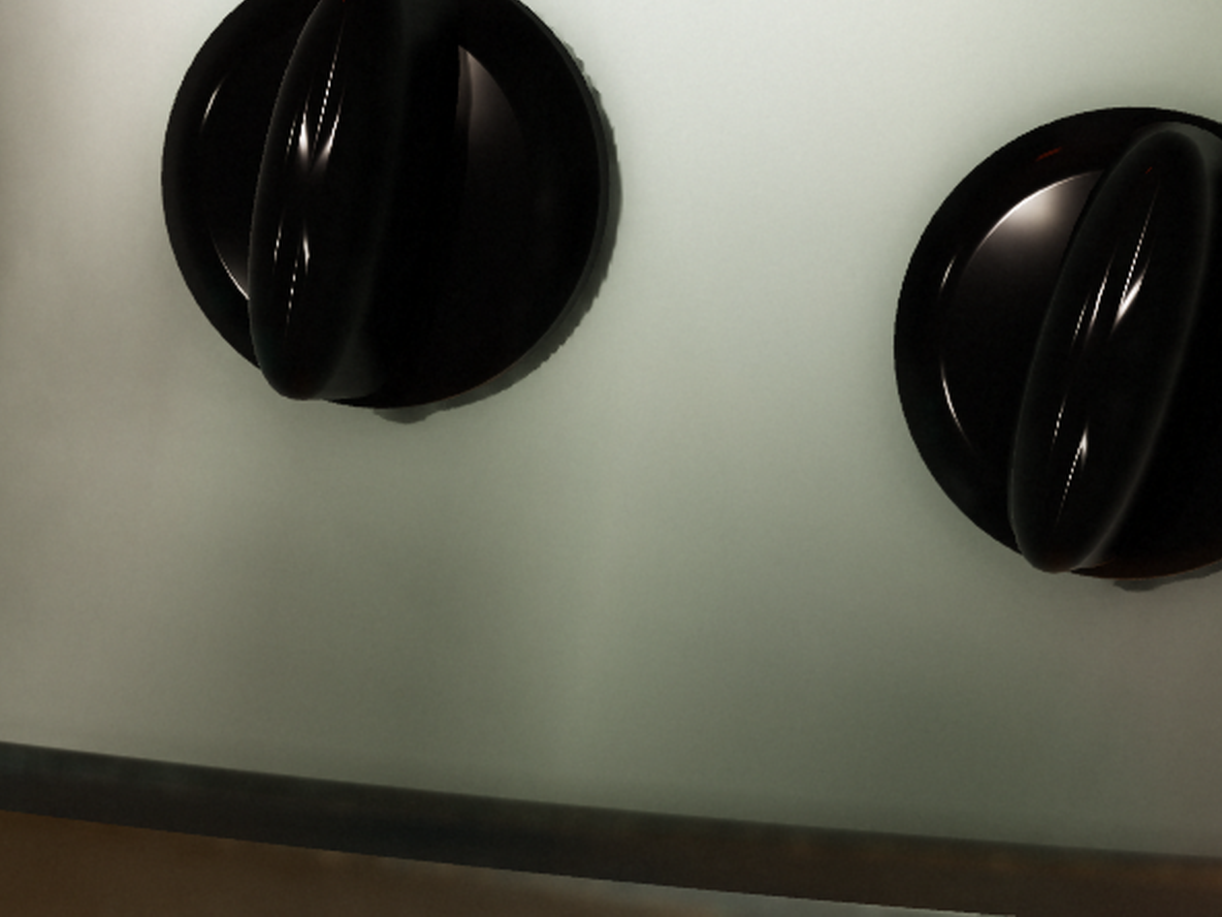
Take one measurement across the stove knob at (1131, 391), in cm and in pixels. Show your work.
Physical span ≈ 4.6 cm
Edges: (1131, 107), (1131, 580)
Span in pixels = 580 − 107 = 473 px
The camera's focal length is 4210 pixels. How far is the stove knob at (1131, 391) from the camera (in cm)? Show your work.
Distance from the camera = focal length × physical span / span in pixels = 4210 × 4.6 / 473 = 40.9 cm
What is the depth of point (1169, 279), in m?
0.39
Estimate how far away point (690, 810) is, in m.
0.43
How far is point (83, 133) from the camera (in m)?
0.44
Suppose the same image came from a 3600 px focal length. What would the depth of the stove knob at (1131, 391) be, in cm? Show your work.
Distance from the camera = focal length × physical span / span in pixels = 3600 × 4.6 / 473 = 35.0 cm
